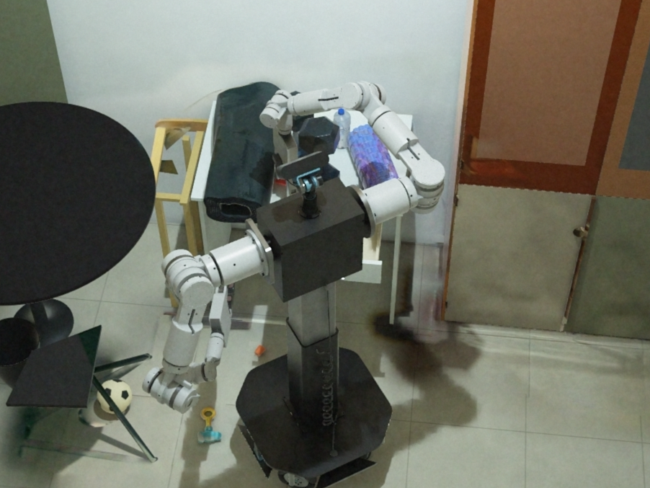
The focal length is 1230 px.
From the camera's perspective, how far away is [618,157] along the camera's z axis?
14.056 ft

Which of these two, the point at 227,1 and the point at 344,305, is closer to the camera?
the point at 227,1

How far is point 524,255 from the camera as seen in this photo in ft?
15.619

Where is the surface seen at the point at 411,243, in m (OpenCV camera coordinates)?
(0.382, -0.003, 5.423)

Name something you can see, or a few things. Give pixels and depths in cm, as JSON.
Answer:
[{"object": "black dumbbell", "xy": [326, 135], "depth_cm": 429.7}, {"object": "cabinet", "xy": [527, 94], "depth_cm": 410.9}, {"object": "wooden furniture", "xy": [447, 249], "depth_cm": 490.4}]

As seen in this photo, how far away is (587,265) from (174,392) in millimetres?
1826

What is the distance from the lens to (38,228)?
4.446 metres

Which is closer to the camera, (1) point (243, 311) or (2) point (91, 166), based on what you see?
(2) point (91, 166)

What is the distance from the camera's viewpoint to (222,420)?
4856 millimetres

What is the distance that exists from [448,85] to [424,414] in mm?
1292

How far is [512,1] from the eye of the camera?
150.20 inches

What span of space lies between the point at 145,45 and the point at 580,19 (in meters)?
1.704

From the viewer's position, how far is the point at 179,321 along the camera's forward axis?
364.7 cm

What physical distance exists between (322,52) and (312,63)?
70mm

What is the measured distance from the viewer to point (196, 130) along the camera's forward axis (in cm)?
485.8

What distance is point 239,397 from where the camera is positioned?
461.9 centimetres

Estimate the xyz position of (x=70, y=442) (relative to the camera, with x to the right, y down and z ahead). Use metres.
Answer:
(-0.993, 0.773, 4.797)

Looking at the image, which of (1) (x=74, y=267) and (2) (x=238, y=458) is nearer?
(1) (x=74, y=267)
